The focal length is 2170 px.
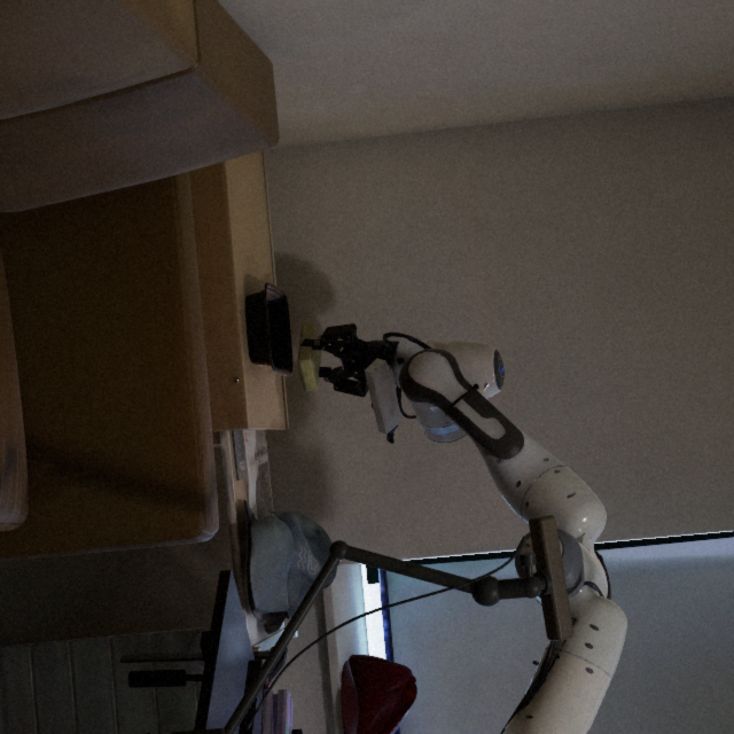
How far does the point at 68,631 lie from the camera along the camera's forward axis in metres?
4.04

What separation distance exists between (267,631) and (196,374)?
53.6 centimetres

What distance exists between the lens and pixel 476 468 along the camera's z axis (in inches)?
155.90

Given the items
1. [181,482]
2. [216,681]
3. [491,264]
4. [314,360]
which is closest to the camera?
[216,681]

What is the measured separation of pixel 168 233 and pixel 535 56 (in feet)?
2.18

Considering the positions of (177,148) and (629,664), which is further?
(629,664)

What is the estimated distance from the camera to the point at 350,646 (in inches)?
161.69

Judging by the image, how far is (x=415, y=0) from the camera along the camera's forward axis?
10.138 feet

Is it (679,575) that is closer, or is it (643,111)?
(643,111)

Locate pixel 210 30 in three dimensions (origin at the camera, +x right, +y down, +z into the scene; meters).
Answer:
(-0.208, -0.447, 2.880)

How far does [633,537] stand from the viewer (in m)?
3.91

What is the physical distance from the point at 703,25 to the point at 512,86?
0.42 meters

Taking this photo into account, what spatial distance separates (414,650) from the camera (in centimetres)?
433.2

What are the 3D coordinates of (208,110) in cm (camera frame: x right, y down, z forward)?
(-21.9, -35.4, 299.0)

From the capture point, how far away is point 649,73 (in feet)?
12.16

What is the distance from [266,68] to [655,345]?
40.18 inches

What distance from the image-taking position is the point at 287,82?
3.53 m
